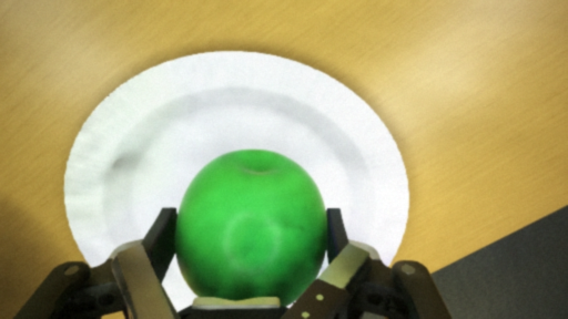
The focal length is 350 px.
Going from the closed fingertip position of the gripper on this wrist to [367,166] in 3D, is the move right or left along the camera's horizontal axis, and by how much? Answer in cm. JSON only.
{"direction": "right", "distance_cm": 7.2}

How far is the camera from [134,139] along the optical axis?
22.3 centimetres

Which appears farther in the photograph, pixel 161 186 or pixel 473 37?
pixel 161 186

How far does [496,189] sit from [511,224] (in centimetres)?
3.7

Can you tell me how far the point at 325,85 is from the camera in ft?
0.67

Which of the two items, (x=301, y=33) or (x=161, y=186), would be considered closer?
(x=301, y=33)

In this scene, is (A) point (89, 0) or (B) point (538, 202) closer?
(A) point (89, 0)

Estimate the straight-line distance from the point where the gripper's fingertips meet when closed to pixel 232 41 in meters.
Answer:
0.10

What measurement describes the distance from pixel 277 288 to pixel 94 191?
0.15 metres

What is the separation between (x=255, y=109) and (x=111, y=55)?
9.0 cm

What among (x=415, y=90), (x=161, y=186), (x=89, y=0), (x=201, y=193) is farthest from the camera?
(x=161, y=186)

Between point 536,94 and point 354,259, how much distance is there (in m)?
0.18

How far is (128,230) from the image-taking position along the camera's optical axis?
256 millimetres

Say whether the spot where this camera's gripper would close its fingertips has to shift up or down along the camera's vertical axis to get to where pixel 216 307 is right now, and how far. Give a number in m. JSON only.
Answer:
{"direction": "down", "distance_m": 0.021}

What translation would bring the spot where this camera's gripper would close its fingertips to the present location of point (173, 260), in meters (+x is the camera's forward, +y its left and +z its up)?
(0.079, 0.069, -0.049)

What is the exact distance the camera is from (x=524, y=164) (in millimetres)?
249

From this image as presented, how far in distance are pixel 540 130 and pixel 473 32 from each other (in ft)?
0.29

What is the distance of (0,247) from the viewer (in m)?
0.27

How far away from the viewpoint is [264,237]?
145mm

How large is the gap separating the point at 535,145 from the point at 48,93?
32.0 cm

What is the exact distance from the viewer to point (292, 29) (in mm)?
206

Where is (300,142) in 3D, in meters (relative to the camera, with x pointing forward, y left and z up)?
(0.235, -0.011, 0.011)

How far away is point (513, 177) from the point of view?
25.4cm

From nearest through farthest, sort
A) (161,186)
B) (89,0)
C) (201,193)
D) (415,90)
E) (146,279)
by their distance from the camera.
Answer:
(146,279) < (201,193) < (89,0) < (415,90) < (161,186)

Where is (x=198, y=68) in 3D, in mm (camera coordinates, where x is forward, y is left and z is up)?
(199, 48, 51)

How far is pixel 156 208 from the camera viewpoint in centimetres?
25.4

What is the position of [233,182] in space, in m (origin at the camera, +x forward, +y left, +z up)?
(0.153, 0.022, -0.010)
